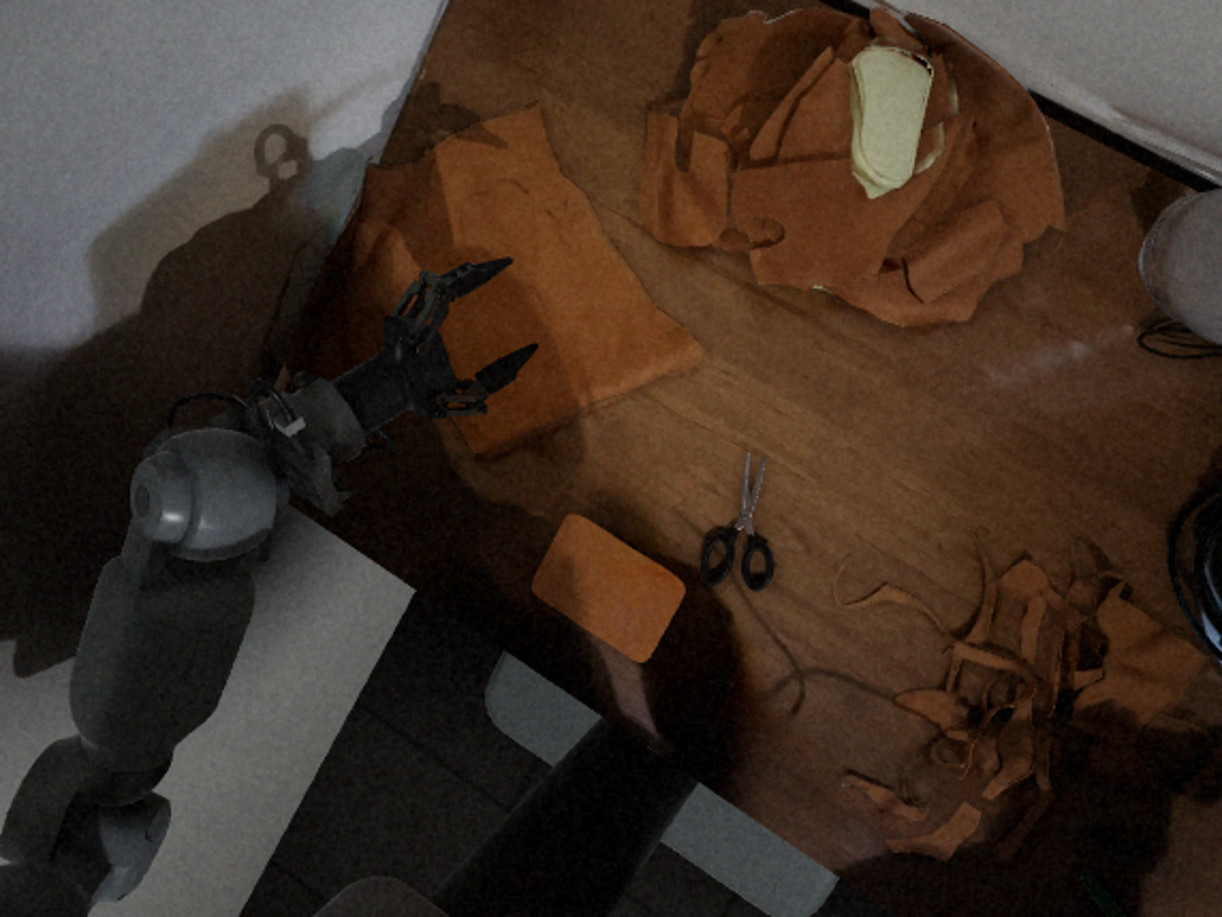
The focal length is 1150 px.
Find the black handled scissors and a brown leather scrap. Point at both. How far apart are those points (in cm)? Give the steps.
Black handled scissors: pixel (750, 550), depth ≈ 100.1 cm
Brown leather scrap: pixel (1137, 667), depth ≈ 90.9 cm
Gap across the image ≈ 31.2 cm
Depth gap = 100.1 − 90.9 = 9.2 cm
Distance = √(gap across the image² + depth gap²) = √(31.2² + 9.2²) = 32.5 cm
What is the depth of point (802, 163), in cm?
87.4
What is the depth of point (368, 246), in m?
1.08
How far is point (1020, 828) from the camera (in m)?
0.97
